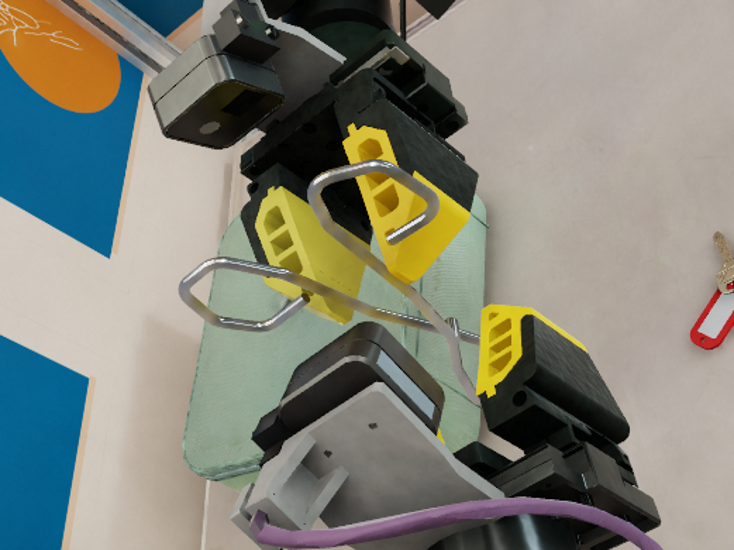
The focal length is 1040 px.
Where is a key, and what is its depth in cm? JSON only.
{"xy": [709, 322], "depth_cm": 63.9}
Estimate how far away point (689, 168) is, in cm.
70.5
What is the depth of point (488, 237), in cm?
81.5
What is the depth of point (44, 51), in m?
1.037
